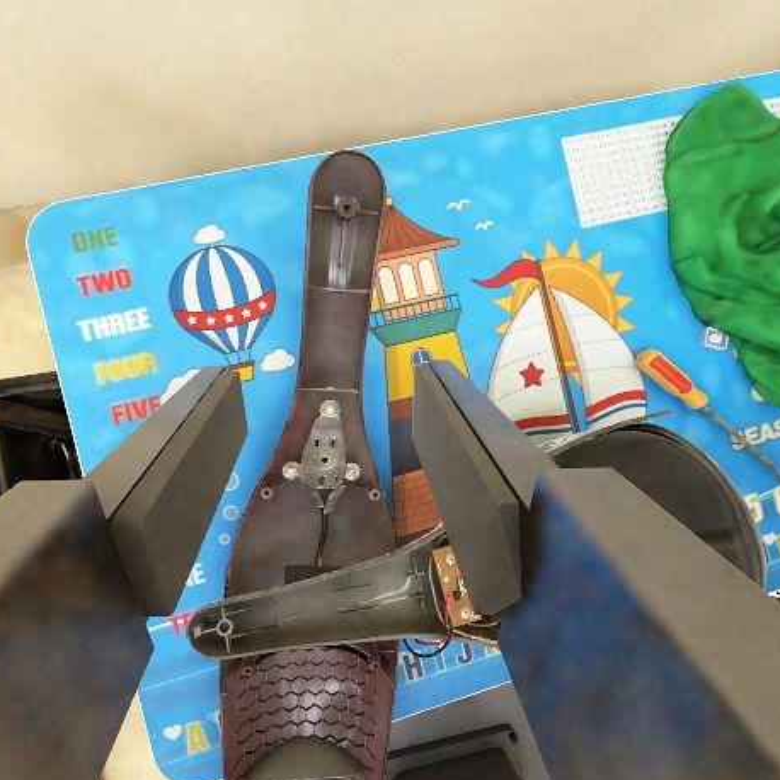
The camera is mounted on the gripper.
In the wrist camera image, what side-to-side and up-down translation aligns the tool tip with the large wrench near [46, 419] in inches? Jog 11.9 inches to the left and 6.1 inches down.
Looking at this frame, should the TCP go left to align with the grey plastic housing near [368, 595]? no
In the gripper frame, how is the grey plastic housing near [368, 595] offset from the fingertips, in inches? The fingertips will meet the grey plastic housing near [368, 595] after a gripper-frame move of 0.7 inches to the right, 5.7 inches down and 2.7 inches forward.
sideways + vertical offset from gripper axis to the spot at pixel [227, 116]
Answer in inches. Needs 3.6 inches to the left and 4.5 inches up to point at the spot at pixel [227, 116].
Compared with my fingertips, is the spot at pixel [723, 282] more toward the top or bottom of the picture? The spot at pixel [723, 282] is closer to the top edge than the fingertips.
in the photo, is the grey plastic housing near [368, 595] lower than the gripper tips Yes.
